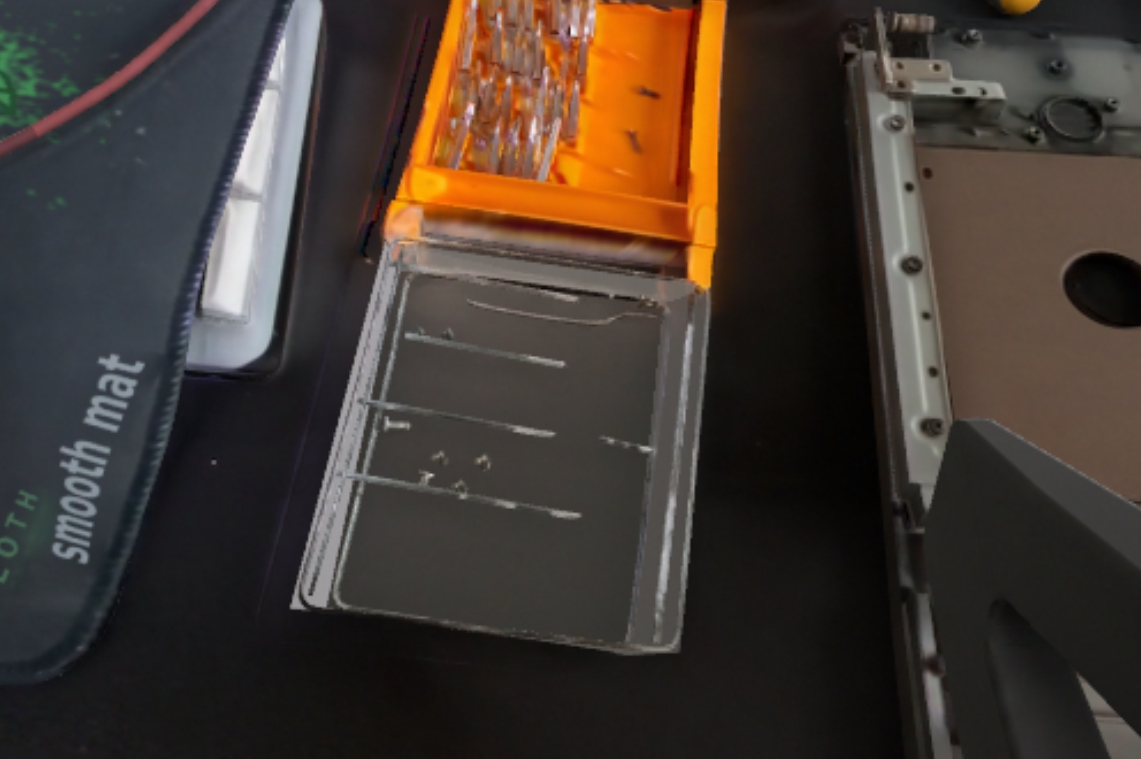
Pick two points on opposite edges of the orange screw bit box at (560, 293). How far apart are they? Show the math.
True size ≈ 9.5 cm
Endpoints: (379, 268), (710, 314)
Size in pixels = √((710 − 379)² + (314 − 268)²) = 334 px
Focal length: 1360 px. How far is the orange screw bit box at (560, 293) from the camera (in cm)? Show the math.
Distance from the camera = focal length × true size / size in pixels = 1360 × 9.5 / 334 = 38.7 cm
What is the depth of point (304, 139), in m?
0.407
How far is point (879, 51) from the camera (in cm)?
42.0
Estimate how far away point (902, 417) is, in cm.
35.0
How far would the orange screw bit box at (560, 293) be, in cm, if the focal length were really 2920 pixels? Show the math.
Distance from the camera = focal length × true size / size in pixels = 2920 × 9.5 / 334 = 83.1 cm
